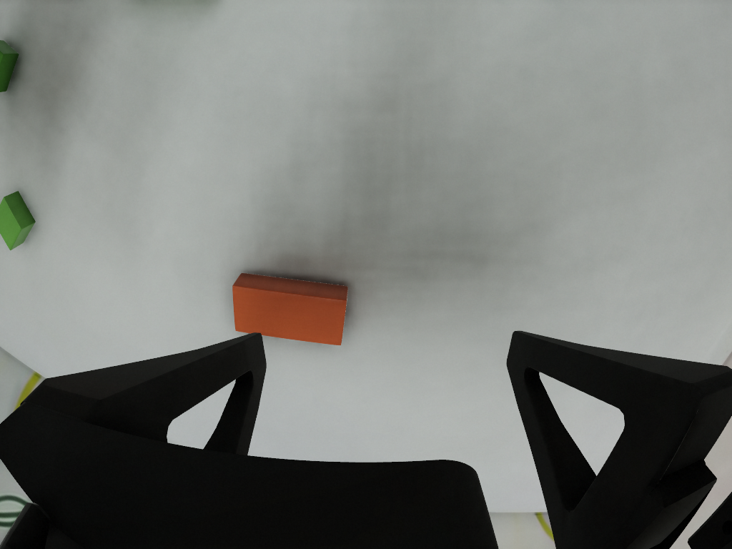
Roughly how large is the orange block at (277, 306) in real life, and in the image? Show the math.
Real size ≈ 5.8 cm
Edges: (233, 301), (345, 316)
Size in the image = √((345 − 233)² + (316 − 301)²) = 113 px
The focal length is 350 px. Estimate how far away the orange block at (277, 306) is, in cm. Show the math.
Distance from the camera = focal length × real size ÷ size in the image = 350 × 5.8 ÷ 113 = 18.0 cm
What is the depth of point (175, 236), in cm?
16.9
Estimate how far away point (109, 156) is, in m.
0.147
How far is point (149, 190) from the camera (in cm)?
15.7
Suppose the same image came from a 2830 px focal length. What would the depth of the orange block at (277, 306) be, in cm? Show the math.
Distance from the camera = focal length × real size ÷ size in the image = 2830 × 5.8 ÷ 113 = 145.3 cm
